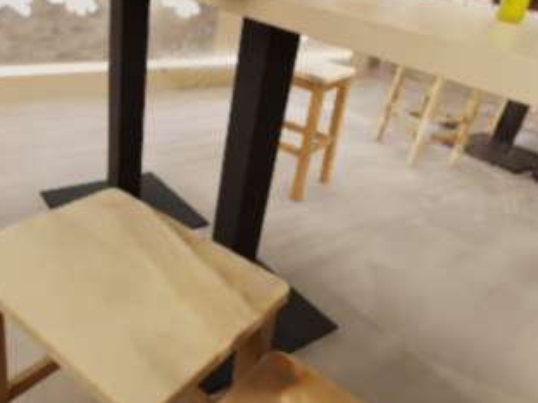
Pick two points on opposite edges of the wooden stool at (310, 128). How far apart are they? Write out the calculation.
Real span ≈ 49.8 cm
Edges: (293, 199), (327, 60)
Span in the image = √((327 − 293)² + (199 − 60)²) = 143 px
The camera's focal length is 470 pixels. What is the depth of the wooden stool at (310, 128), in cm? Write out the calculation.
Depth = focal length × real span ÷ span in the image = 470 × 49.8 ÷ 143 = 163.7 cm
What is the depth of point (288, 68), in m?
0.85
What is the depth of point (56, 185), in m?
1.58
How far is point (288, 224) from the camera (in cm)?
153.4
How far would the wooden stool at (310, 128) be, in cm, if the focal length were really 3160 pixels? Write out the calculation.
Depth = focal length × real span ÷ span in the image = 3160 × 49.8 ÷ 143 = 1100.5 cm
